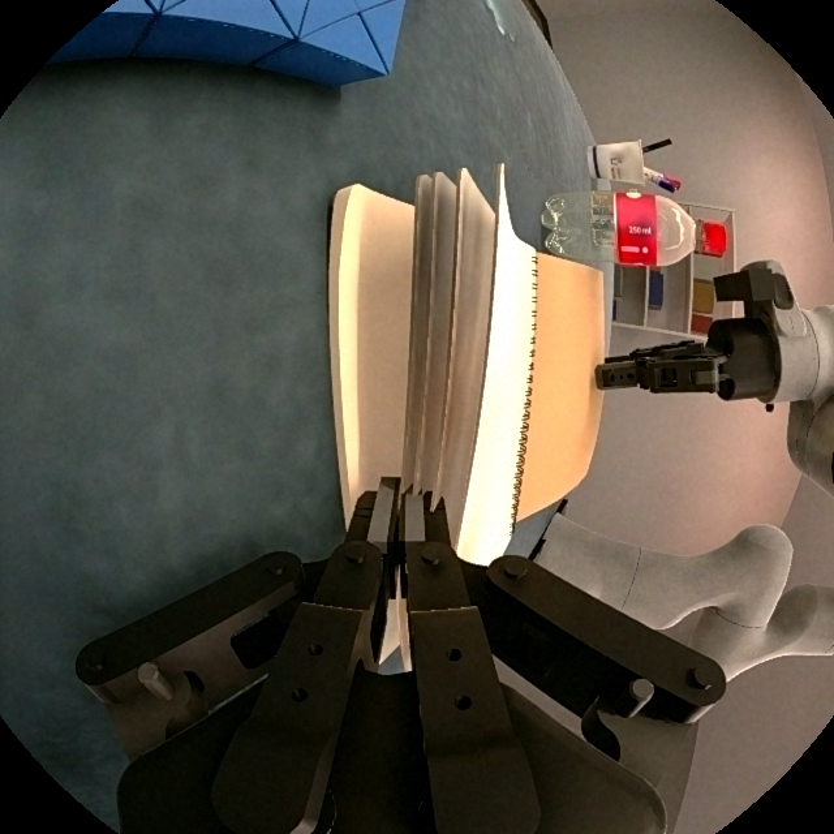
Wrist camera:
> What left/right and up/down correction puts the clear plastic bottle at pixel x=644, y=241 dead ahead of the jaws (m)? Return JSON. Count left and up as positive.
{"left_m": -0.162, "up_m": 0.120}
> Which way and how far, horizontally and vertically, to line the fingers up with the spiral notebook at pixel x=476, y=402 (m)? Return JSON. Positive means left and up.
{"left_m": -0.029, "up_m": 0.028}
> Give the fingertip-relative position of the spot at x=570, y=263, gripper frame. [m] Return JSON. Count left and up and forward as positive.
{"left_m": -0.116, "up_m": 0.099, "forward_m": 0.149}
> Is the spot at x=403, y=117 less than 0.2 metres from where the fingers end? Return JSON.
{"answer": true}
